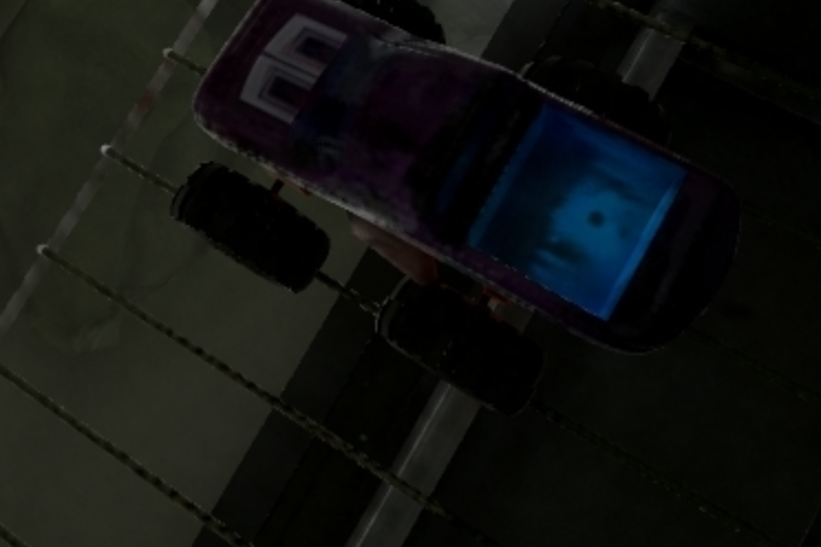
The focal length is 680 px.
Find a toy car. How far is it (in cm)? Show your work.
Pixel: (596, 223)
Endpoints: (221, 49), (693, 321)
Size in the image = sqrt((693 - 221)**2 + (321 - 49)**2) = 545 px
Actual size ~ 6.9 cm
Depth = focal length * actual size / size in the image = 680 * 6.9 / 545 = 8.6 cm
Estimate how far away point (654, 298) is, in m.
0.074
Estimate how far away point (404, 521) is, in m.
0.153
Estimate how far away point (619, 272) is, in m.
0.081
